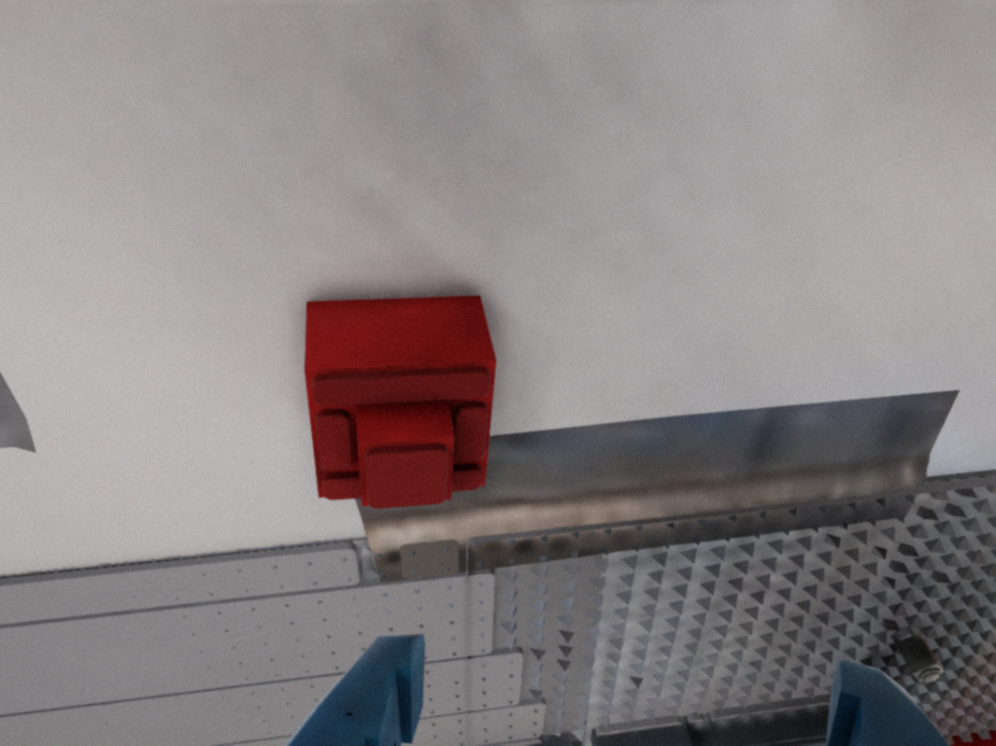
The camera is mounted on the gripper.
horizontal and vertical end effector correction for the red block near column 377, row 388 - left by 2.4 cm; up by 0.6 cm
TCP lateral offset to point column 453, row 82 - left by 1.1 cm
the red block near column 377, row 388 forward offset from fingertips along the tool axis - 4.8 cm
point column 769, row 634 sideways distance from gripper - right by 8.0 cm
sideways offset of point column 881, row 23 from fingertips - right by 5.7 cm
